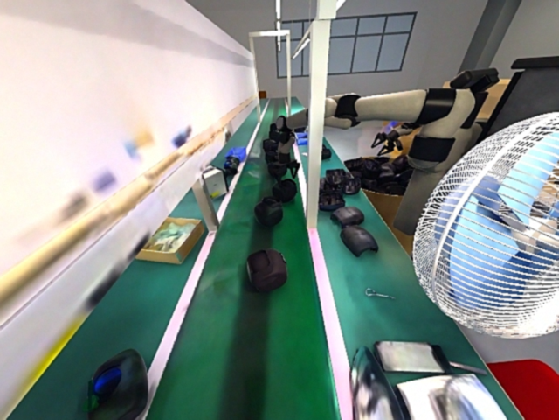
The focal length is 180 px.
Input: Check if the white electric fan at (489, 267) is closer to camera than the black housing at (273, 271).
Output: Yes
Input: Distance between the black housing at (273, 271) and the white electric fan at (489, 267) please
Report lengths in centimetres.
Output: 44.3 cm
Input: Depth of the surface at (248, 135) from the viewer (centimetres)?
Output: 211.2 cm
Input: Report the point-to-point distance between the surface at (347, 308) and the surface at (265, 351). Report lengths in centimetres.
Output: 24.6 cm
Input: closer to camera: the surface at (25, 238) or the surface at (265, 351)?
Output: The surface at (25, 238)
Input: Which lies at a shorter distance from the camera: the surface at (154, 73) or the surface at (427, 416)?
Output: The surface at (427, 416)
